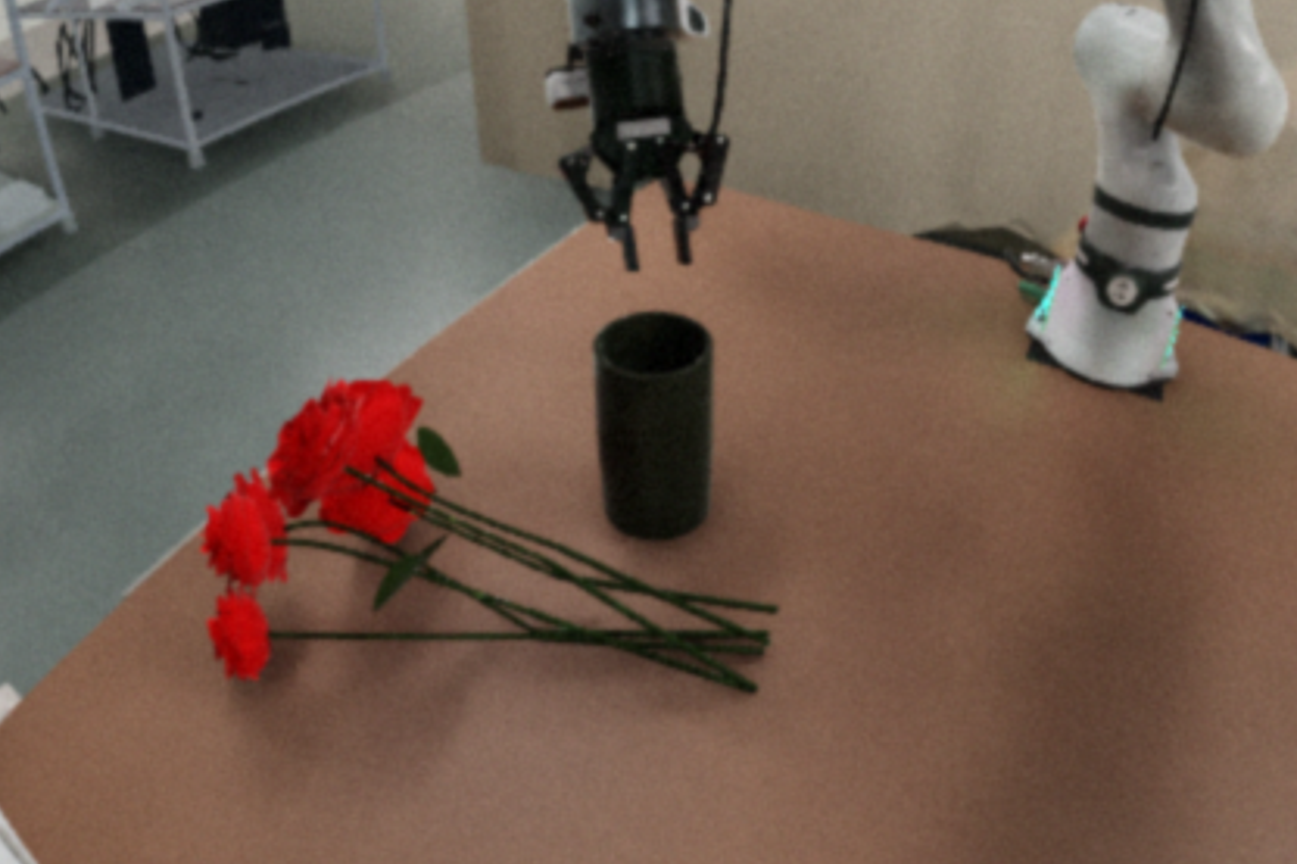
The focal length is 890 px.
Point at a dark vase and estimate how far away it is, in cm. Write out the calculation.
Pixel: (668, 494)
Edges: (653, 311), (653, 539)
Apparent size = 539 − 311 = 228 px
Actual size ≈ 18.4 cm
Distance from the camera = focal length × actual size ÷ apparent size = 890 × 18.4 ÷ 228 = 71.8 cm
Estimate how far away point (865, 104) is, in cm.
237.3
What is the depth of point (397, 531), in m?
0.702
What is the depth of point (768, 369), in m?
0.927
